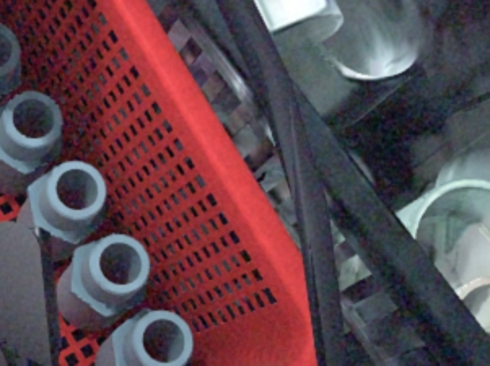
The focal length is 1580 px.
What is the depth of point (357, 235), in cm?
57.7
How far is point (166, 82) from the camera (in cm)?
60.5
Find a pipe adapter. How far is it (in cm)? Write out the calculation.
Location: (96, 303)
Opposite edges: (79, 247), (125, 312)
Size in the image = sqrt((125 - 79)^2 + (312 - 247)^2) = 80 px
Actual size ≈ 3.3 cm
Depth = focal length * actual size / size in the image = 1580 * 3.3 / 80 = 65.2 cm
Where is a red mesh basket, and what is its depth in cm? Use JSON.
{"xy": [220, 156], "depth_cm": 59.8}
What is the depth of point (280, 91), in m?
0.247
